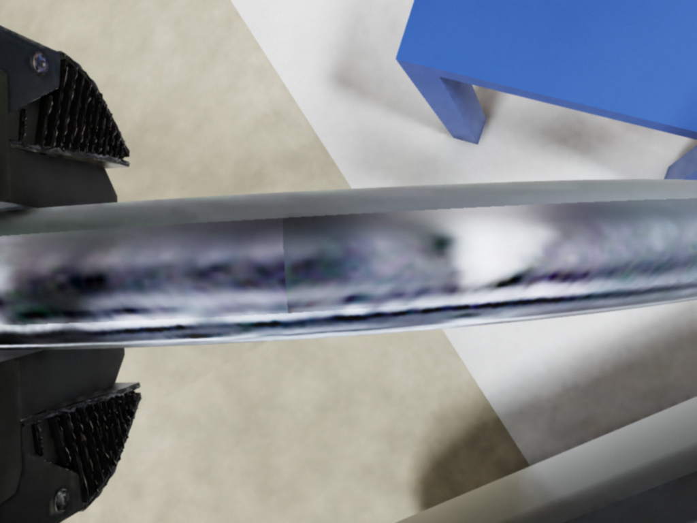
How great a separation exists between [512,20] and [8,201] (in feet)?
1.248

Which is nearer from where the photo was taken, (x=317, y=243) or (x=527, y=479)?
(x=317, y=243)

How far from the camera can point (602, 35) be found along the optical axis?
1.336ft

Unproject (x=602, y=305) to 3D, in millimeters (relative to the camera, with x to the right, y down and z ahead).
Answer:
(54, 9, 133)

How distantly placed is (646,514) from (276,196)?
1.410ft

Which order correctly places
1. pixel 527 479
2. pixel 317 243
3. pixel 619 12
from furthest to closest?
pixel 527 479 > pixel 619 12 > pixel 317 243

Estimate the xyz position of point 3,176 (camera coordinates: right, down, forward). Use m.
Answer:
(-0.068, -0.017, 0.123)

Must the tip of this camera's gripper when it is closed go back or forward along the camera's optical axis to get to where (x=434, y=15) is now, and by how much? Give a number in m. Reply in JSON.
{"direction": "forward", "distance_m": 0.247}

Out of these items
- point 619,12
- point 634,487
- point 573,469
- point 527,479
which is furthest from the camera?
point 527,479

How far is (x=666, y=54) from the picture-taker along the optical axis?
396 mm

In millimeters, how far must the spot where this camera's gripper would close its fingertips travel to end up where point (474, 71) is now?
319

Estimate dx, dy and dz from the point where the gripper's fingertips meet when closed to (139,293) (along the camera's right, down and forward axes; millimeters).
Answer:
(35, 1, -78)

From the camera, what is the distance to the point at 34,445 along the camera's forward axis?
0.131 metres

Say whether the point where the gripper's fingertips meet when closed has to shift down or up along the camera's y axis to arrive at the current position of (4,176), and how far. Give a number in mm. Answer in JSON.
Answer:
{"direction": "up", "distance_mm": 21}

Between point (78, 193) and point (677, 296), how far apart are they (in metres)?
0.148

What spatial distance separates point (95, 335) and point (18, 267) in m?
0.019

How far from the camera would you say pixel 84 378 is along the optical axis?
160 millimetres

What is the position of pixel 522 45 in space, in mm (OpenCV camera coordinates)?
(118, -147, 422)

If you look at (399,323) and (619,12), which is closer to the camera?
(399,323)

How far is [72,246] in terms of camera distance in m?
0.118

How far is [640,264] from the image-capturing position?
125mm

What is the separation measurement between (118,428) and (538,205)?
0.122 m

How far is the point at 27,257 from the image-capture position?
0.120 metres

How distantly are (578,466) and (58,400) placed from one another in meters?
0.487

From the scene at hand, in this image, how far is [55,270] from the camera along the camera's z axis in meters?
0.118

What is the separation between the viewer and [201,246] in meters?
0.114

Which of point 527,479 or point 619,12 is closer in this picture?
point 619,12
